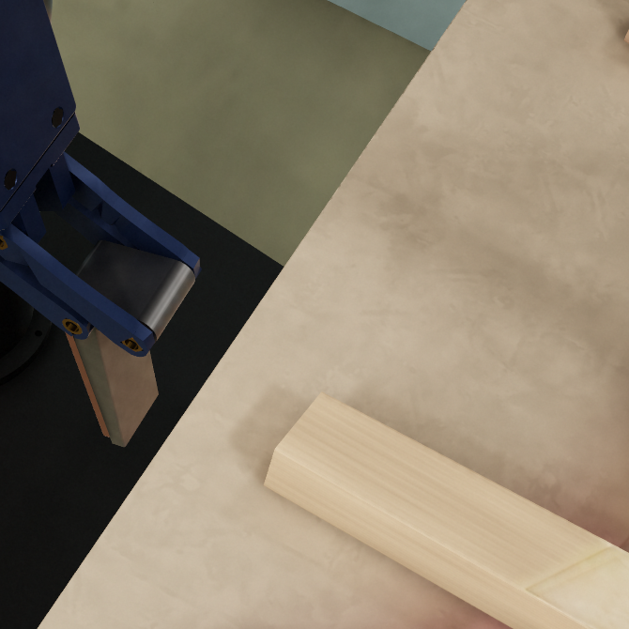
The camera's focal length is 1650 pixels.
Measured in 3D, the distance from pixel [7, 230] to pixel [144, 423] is 102 cm.
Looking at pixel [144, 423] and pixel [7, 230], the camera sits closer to pixel [7, 230].
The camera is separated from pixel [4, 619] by 130 cm.
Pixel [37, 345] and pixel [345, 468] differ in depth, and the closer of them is pixel [345, 468].
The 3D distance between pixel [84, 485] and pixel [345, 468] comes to 59 cm.
